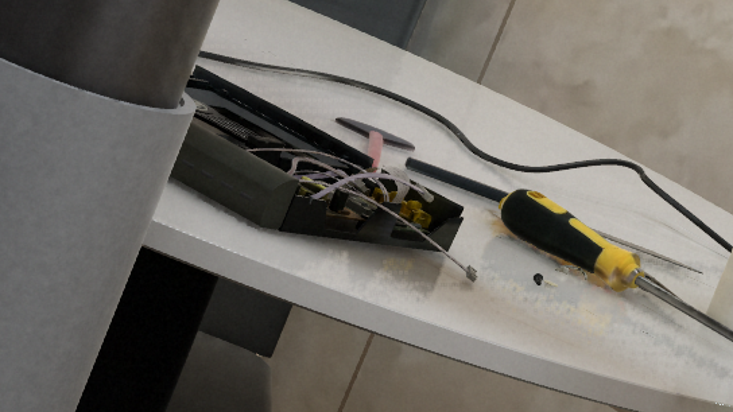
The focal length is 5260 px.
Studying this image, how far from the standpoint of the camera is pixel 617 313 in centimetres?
332.7

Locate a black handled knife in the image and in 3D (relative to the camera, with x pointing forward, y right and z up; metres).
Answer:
(415, 163), at (3.526, 0.033, 0.028)

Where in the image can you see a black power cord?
(477,151)

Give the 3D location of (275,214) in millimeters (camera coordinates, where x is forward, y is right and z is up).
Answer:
(3129, -54, -5)

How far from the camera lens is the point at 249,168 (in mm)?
3133

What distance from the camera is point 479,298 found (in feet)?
10.47

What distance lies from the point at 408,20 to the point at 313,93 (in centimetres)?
65.6

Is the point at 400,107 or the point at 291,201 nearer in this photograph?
the point at 291,201

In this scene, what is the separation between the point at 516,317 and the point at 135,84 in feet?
1.34

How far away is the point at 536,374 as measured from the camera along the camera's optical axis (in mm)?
3094

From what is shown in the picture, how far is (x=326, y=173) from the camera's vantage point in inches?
127.37

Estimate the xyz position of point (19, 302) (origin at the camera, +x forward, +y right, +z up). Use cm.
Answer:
(286.1, -18.8, -5.2)

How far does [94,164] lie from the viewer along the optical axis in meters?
2.85

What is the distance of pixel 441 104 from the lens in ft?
12.66

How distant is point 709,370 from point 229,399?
2.684ft

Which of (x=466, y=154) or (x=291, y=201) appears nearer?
(x=291, y=201)

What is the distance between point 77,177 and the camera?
2851 millimetres

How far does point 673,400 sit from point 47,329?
451mm

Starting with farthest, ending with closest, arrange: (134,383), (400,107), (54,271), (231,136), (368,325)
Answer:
(400,107) → (134,383) → (231,136) → (368,325) → (54,271)
